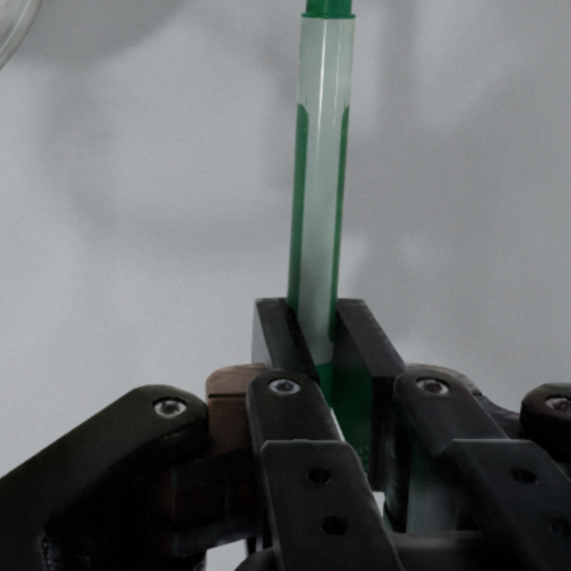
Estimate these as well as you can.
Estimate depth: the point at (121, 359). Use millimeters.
273 mm

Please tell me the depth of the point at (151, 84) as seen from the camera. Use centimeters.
23.9 cm

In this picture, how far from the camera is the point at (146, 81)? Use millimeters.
238 mm

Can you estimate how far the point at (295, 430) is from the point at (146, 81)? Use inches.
6.1 in

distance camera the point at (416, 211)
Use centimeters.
27.0 cm

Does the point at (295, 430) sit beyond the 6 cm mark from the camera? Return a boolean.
true

